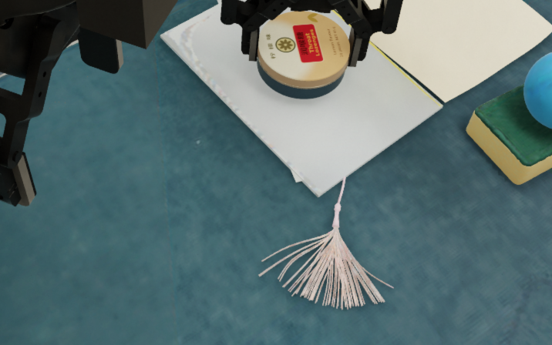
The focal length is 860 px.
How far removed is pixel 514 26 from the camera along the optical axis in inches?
31.00

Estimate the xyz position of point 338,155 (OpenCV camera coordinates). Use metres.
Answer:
(0.050, -0.014, 0.695)

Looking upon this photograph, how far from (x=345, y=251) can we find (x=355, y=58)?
0.555 feet

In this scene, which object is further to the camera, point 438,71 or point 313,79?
point 438,71

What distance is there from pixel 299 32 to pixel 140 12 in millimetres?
451

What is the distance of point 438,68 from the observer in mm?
758

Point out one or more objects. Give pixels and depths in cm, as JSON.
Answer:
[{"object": "round tin", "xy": [318, 93], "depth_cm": 71.1}]

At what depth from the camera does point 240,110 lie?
0.714 m

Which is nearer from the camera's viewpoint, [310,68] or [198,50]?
[310,68]

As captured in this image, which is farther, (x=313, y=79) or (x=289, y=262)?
(x=313, y=79)

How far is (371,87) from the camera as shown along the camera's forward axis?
739 mm

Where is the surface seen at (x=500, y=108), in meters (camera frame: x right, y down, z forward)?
(0.184, -0.053, 0.703)

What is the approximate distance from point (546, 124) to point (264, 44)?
9.21 inches

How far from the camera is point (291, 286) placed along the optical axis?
0.625m

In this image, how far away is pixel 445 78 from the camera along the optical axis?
75.2 cm

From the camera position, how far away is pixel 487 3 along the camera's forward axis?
80.2 cm

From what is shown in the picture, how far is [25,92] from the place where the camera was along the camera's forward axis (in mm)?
360

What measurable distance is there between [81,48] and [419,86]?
0.367m
